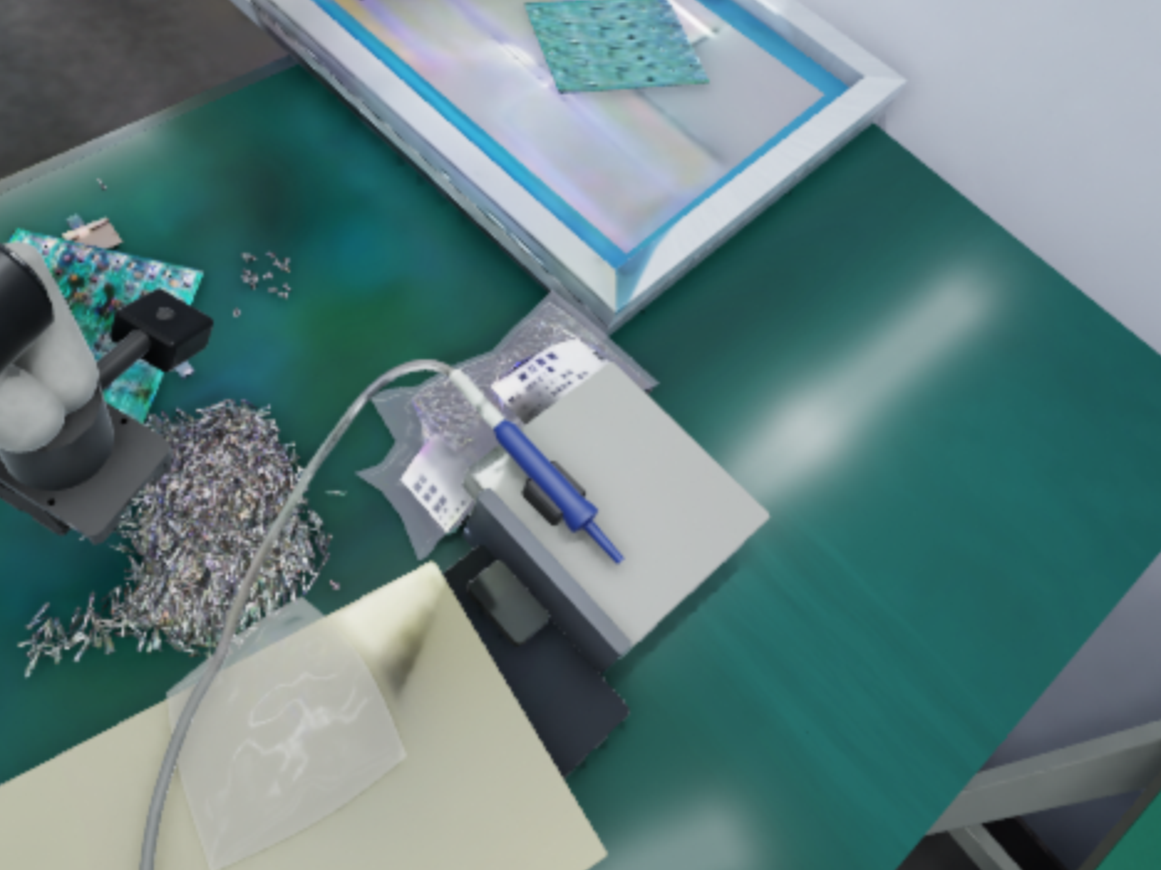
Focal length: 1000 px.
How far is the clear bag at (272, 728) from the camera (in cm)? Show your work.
Real size ≈ 11.4 cm
Opposite edges: (181, 779), (370, 674)
Apparent size = √((370 − 181)² + (779 − 674)²) = 216 px
Depth = focal length × real size ÷ apparent size = 1000 × 11.4 ÷ 216 = 52.8 cm
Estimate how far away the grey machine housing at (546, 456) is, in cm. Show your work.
Real size ≈ 20.3 cm
Opposite edges: (459, 369), (687, 597)
Apparent size = √((687 − 459)² + (597 − 369)²) = 322 px
Depth = focal length × real size ÷ apparent size = 1000 × 20.3 ÷ 322 = 63.0 cm
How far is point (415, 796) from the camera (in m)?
0.537
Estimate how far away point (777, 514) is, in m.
0.725
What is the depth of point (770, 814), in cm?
61.6
